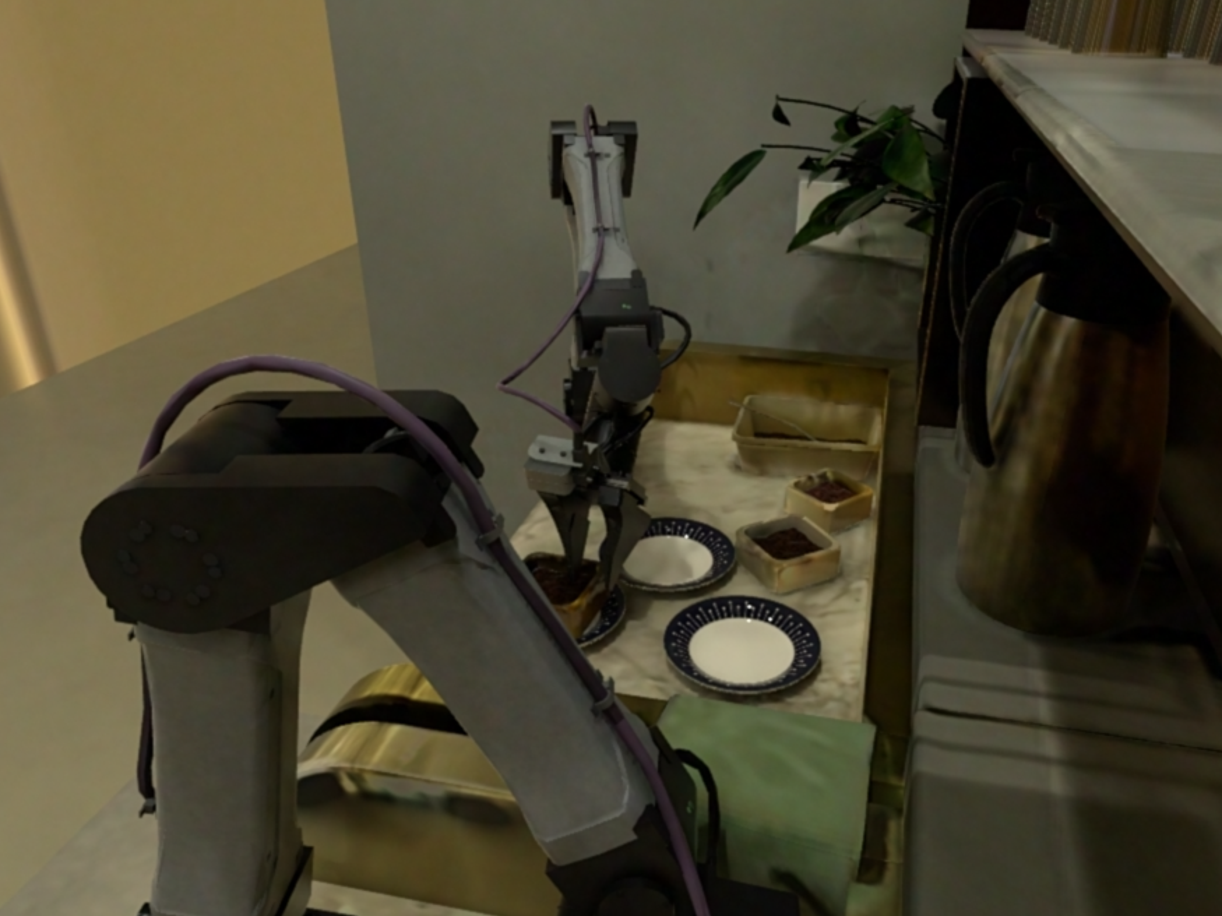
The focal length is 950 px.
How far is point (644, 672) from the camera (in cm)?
89.7
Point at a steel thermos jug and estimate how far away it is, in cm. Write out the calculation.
Position in the image: (1074, 433)
Edge pixels: (966, 441), (1164, 447)
Span in the image = √((1164 − 966)² + (447 − 441)²) = 198 px
Actual span ≈ 12.8 cm
Distance = focal length × actual span ÷ span in the image = 950 × 12.8 ÷ 198 = 61.4 cm
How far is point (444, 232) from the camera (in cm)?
142.9
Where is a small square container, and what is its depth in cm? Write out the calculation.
Position in the image: (784, 563)
Edge pixels: (741, 564), (834, 540)
Span in the image = √((834 − 741)² + (564 − 540)²) = 96 px
Actual span ≈ 10.6 cm
Distance = focal length × actual span ÷ span in the image = 950 × 10.6 ÷ 96 = 104.9 cm
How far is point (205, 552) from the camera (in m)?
0.345
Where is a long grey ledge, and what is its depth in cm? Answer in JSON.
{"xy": [961, 656], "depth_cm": 65.3}
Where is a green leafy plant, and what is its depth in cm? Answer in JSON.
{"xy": [891, 159], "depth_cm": 87.0}
